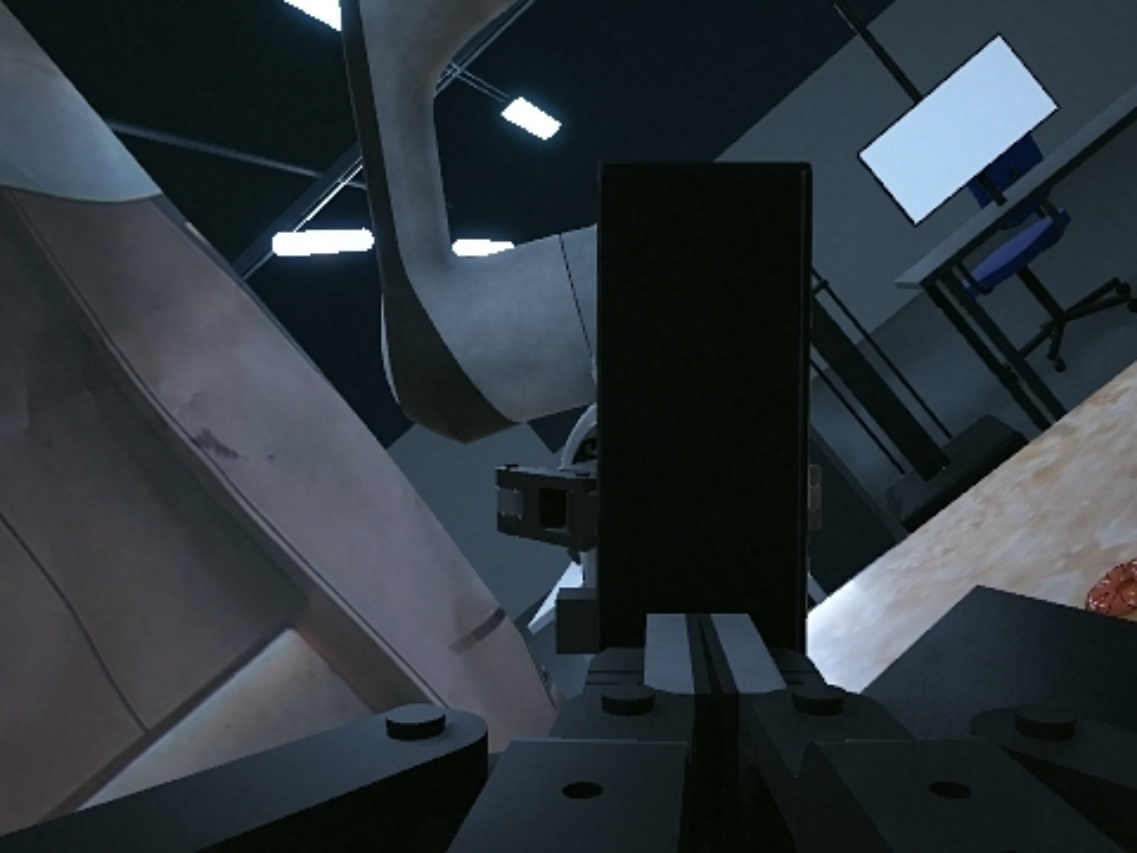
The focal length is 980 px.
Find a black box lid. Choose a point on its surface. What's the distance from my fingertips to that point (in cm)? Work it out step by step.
Where the fingertips would meet: at (698, 704), depth ≈ 12.6 cm
Black box lid: at (723, 356), depth ≈ 13.2 cm
Forward = object depth - fingertip depth = 13.2 - 12.6 = 0.6 cm
Right of the fingertips ≈ 0.4 cm
Down from the fingertips ≈ -4.5 cm
Distance = √(forward² + right² + down²) = √(0.6² + 0.4² + (-4.5)²) = 4.6 cm
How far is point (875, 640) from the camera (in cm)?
83.9
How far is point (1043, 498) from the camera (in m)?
0.84
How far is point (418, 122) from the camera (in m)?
0.49
